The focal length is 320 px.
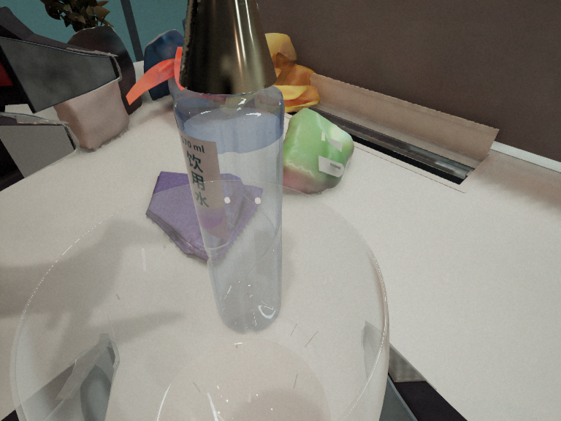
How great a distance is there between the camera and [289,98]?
646mm

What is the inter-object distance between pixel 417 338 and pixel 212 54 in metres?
0.280

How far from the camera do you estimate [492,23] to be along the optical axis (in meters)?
0.461

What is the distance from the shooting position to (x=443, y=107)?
1.840 feet

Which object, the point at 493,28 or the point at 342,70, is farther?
the point at 342,70

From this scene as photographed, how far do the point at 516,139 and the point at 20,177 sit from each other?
0.613 metres

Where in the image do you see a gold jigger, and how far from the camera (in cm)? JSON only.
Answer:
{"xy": [224, 58], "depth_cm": 14.9}

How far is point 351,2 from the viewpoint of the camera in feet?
1.933

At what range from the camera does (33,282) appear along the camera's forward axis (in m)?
0.334

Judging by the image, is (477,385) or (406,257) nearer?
(477,385)

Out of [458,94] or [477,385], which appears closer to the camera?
[477,385]

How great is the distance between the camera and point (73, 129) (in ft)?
1.677

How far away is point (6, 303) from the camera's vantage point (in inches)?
12.38

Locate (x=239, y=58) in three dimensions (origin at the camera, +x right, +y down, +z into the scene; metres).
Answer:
(-0.019, -0.071, 0.151)

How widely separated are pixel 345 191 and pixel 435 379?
10.04 inches

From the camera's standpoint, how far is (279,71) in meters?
0.668

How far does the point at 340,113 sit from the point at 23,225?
561 mm

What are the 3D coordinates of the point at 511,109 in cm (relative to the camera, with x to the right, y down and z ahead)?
(35.2, -15.4, 49.2)
